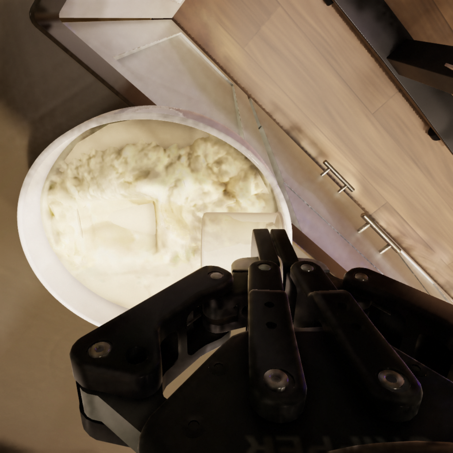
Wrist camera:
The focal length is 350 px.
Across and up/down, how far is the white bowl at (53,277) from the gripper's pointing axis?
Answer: Go 13.5 cm to the left and 4.4 cm down.
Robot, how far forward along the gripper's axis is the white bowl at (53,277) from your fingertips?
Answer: 4.6 cm from the fingertips.
